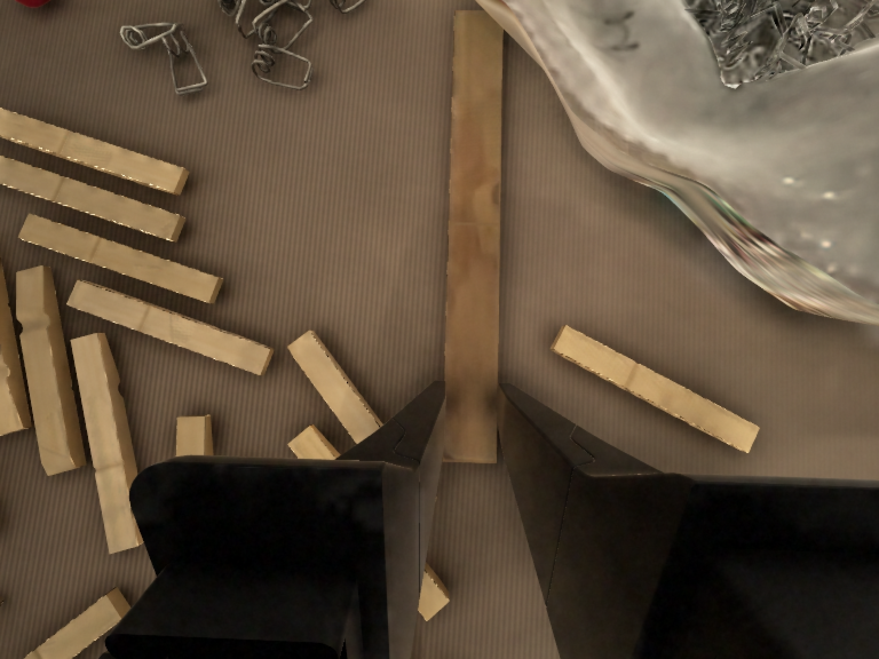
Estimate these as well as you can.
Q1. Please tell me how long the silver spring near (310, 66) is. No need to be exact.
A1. 2 cm

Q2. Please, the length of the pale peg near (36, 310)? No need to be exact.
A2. 7 cm

